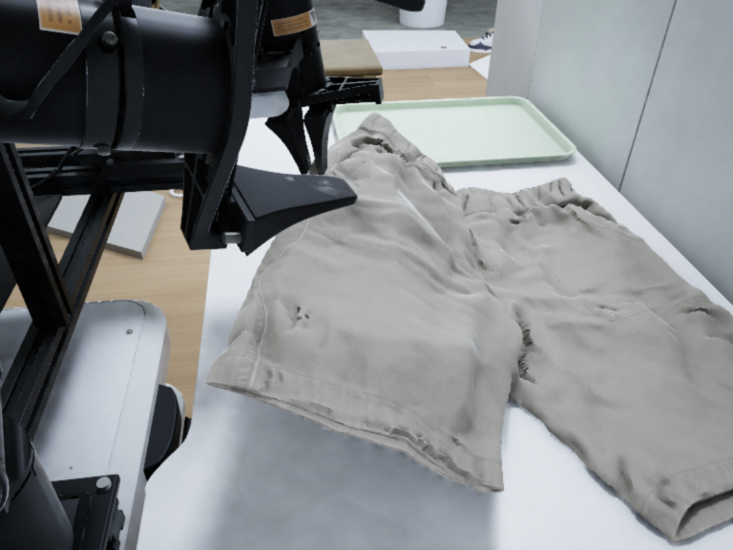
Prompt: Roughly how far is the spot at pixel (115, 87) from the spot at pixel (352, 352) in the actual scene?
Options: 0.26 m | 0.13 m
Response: 0.26 m

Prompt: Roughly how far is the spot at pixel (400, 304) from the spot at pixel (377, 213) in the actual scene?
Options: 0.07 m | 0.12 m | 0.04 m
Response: 0.12 m

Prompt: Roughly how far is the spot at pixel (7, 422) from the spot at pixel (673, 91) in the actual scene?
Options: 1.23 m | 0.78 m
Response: 0.78 m

